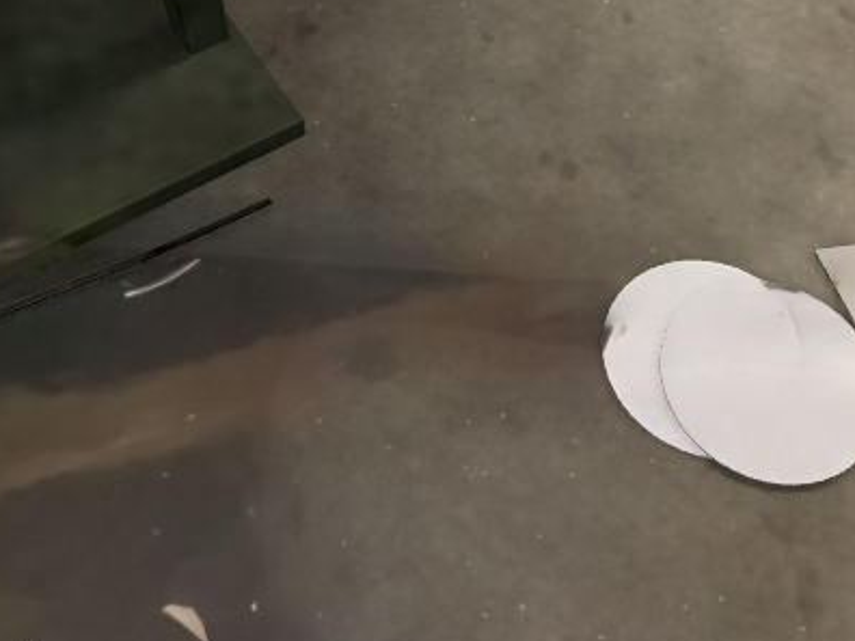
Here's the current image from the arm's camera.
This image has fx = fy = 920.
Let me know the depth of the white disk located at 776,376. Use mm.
Roughly 862 mm
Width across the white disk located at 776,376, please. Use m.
Roughly 0.202 m
